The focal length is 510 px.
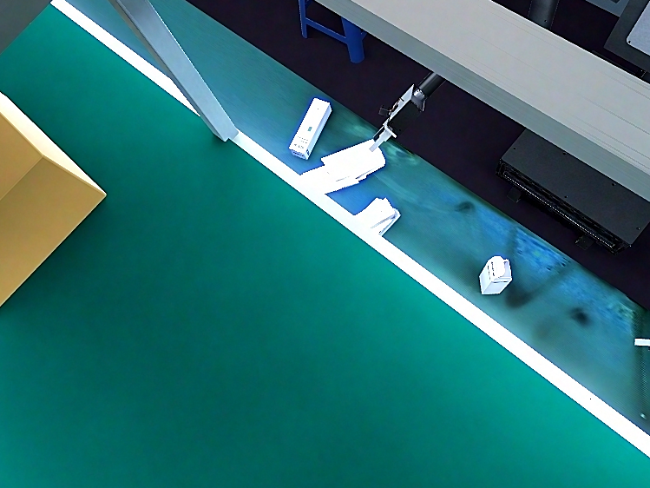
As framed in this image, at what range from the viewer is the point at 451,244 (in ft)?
4.562

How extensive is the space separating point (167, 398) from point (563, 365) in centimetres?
93.7

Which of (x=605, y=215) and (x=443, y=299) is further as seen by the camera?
(x=605, y=215)

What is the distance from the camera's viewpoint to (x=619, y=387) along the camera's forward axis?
4.037 ft

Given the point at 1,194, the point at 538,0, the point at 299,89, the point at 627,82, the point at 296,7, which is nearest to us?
the point at 627,82

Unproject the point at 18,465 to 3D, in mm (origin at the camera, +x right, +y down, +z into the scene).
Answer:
(-580, 420, 973)

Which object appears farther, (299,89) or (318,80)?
(318,80)

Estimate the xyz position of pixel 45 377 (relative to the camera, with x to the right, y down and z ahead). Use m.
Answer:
(-0.550, 0.262, 1.011)

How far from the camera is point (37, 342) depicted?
3.393ft

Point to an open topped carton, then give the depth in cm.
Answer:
(499, 272), 113.6 cm

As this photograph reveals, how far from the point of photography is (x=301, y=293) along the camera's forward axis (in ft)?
3.180

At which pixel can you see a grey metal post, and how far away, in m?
[184,75], 0.869 m

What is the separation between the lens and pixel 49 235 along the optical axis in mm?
1046

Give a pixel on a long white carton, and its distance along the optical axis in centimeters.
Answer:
(308, 140), 149.6 centimeters

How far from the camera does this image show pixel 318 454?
888 millimetres

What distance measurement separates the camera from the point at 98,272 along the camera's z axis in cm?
105.3

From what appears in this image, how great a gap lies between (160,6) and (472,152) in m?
1.360

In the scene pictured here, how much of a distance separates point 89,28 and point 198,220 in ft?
2.007

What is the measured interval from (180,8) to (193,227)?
1087mm

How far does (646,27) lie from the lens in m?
1.100
